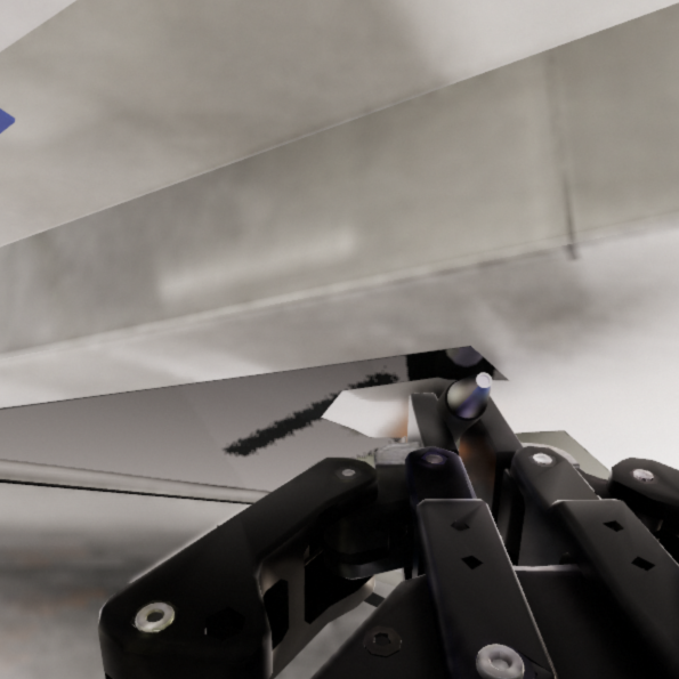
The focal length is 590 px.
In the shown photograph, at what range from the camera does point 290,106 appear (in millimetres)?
81

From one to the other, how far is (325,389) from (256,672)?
0.094 meters

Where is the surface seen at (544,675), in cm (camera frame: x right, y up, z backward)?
(2.3, -3.8, -6.6)

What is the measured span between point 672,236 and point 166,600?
0.281ft

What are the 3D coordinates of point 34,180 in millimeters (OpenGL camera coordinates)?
(-51, 26, -99)

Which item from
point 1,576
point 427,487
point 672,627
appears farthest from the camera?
point 1,576

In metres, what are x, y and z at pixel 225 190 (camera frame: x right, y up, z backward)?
(-0.023, 0.031, -0.122)

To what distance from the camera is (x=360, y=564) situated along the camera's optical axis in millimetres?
117

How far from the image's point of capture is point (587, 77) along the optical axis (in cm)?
8.9

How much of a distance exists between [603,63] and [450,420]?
0.279 ft

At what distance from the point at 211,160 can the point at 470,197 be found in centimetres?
4.1

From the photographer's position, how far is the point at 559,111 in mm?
90

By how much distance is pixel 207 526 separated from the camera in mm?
523

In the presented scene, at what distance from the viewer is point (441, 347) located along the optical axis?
0.127m

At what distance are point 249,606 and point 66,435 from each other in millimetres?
201

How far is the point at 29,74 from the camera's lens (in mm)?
76

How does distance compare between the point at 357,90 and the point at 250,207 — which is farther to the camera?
the point at 250,207

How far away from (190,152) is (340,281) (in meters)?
0.031

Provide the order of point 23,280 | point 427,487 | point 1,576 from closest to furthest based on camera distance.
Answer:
point 427,487
point 23,280
point 1,576

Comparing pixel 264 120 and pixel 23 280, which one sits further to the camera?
pixel 23 280

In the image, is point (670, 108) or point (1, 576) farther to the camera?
point (1, 576)

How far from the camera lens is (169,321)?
0.391 ft

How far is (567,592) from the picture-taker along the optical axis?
0.089 metres
